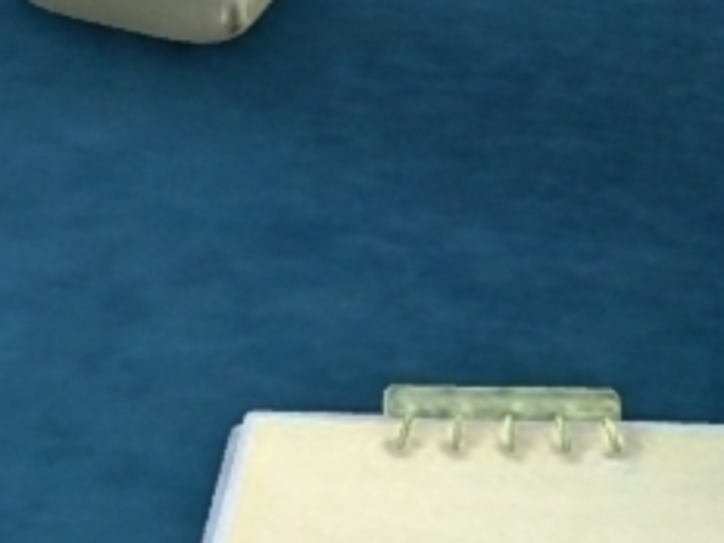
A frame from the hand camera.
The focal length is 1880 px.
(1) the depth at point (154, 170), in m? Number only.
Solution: 0.384
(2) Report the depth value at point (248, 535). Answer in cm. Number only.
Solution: 28.8
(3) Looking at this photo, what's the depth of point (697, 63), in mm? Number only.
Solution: 435
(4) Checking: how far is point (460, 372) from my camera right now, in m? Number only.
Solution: 0.337
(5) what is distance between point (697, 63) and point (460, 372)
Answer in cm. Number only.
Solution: 13.1
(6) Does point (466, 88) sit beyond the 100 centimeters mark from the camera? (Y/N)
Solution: N
